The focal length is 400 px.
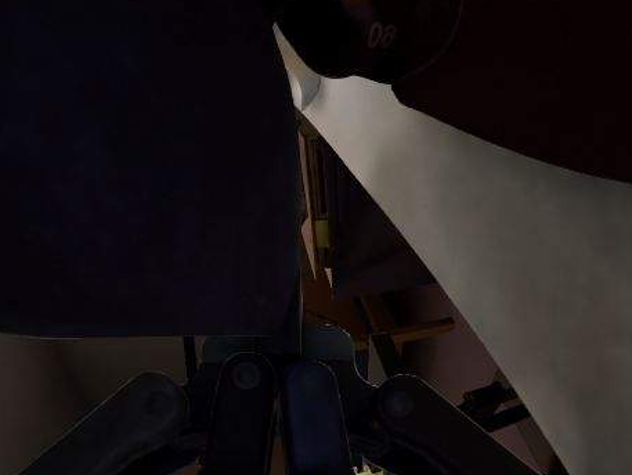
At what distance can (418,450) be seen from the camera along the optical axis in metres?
0.070

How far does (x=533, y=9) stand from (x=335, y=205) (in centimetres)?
94.5

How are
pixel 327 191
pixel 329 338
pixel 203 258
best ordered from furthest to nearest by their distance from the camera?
pixel 327 191 > pixel 329 338 > pixel 203 258

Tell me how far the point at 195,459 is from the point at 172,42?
0.092 m

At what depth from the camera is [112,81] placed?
0.052 meters

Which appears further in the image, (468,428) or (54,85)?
(468,428)

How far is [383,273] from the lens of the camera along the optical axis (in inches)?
43.48

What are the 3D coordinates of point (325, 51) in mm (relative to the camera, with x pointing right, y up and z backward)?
(6, 92, -183)

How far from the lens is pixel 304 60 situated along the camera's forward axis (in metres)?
0.186

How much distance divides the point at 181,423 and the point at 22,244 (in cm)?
4.7

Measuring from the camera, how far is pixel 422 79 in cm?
8.9

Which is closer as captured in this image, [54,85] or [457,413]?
[54,85]

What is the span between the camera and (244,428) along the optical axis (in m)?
0.070

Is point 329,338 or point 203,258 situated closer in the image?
point 203,258

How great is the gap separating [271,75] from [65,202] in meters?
0.054

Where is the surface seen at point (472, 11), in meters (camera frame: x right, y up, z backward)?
(0.029, 0.039, -0.059)

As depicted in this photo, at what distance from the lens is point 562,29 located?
0.043 metres

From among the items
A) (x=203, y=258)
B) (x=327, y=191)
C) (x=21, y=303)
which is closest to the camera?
(x=21, y=303)

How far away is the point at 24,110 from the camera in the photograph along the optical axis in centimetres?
4.3

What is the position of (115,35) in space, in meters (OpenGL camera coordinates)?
(-0.031, 0.031, -0.050)

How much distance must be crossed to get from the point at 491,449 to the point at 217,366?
0.062m

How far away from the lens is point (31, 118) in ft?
0.143

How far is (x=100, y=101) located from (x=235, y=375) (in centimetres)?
5.8
